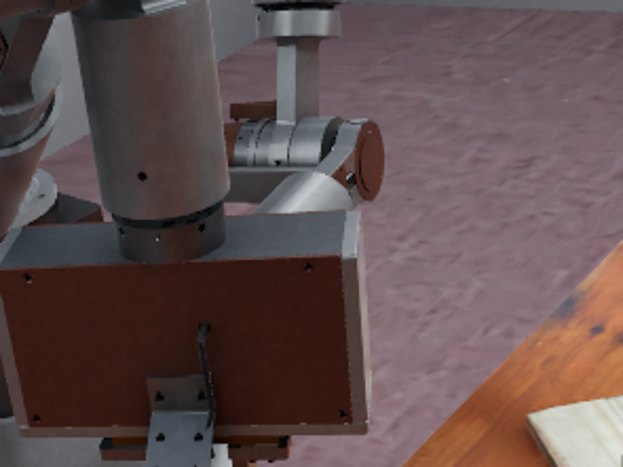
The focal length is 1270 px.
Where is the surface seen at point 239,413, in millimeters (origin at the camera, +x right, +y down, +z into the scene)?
(-30, 75, 527)

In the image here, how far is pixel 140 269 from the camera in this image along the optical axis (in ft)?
1.646

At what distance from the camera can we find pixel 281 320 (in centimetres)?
50.7

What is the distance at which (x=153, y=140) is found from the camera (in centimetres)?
47.4

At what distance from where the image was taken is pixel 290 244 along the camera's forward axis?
507 mm

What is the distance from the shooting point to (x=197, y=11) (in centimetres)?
46.8

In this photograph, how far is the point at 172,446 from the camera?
51.6 centimetres

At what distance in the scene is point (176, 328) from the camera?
51.2 centimetres

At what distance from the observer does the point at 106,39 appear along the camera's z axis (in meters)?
0.460

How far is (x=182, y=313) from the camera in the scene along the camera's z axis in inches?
20.04
